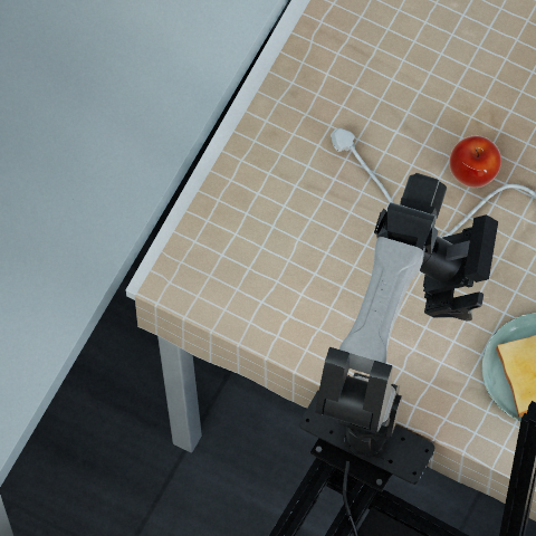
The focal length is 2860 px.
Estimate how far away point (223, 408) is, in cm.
510.5
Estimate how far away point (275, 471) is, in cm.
506.0
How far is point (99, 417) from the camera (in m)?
5.096
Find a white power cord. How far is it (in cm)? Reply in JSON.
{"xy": [338, 136], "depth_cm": 444.4}
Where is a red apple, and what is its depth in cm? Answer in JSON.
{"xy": [467, 169], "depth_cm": 439.6}
